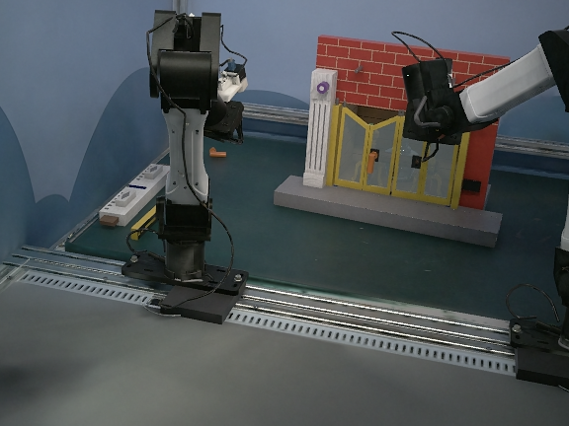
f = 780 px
Q: The spot at pixel (x=198, y=399) further away than the long white block @ (x=133, y=198)?
A: nope
Q: Now find how far the spot at pixel (x=249, y=265) is from the long white block @ (x=133, y=198).
A: They're about 0.32 m apart.
Q: Give the depth of the spot at pixel (x=37, y=60) relative to the camera.
A: Maybe 1.33 m.
Q: Find the distance between the spot at pixel (x=498, y=134) and the camera.
A: Around 1.82 m.
Q: What depth would a depth sensor at the camera report for the spot at pixel (x=249, y=265)?
A: Looks like 1.35 m.
Q: Please report the distance between the lens and the spot at pixel (x=244, y=167).
A: I'd say 1.79 m.
